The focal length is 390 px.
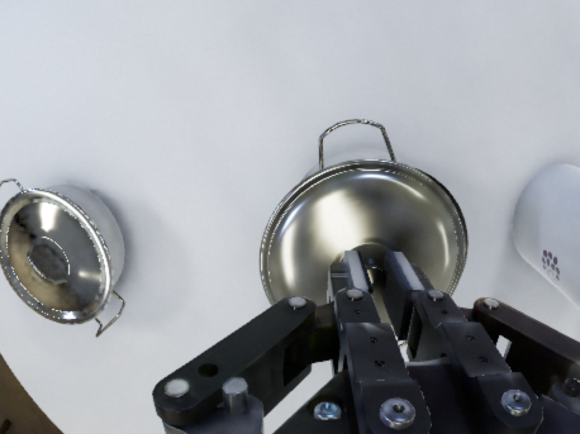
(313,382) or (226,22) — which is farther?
(313,382)

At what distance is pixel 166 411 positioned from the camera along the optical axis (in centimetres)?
7.3

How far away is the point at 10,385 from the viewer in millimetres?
1297

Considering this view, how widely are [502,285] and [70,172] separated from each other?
329mm

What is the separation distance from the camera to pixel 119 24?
0.217 metres

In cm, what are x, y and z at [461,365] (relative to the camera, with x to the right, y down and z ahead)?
(4.0, 3.4, 8.1)

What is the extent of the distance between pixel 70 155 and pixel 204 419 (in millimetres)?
232

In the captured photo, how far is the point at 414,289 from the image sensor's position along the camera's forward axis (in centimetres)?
12.8

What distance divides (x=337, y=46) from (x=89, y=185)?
0.190 meters

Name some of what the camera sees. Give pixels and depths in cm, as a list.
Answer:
- steel pot lid (61, 271): 23.1 cm

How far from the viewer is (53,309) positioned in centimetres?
24.4

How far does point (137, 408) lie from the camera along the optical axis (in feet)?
1.042

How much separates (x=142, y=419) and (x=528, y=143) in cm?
40.1

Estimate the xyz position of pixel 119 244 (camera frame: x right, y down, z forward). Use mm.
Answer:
(-117, 19, 252)

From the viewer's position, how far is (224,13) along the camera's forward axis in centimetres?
21.5

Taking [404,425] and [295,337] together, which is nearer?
[404,425]

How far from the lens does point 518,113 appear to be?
0.227 m

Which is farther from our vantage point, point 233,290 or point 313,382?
point 313,382
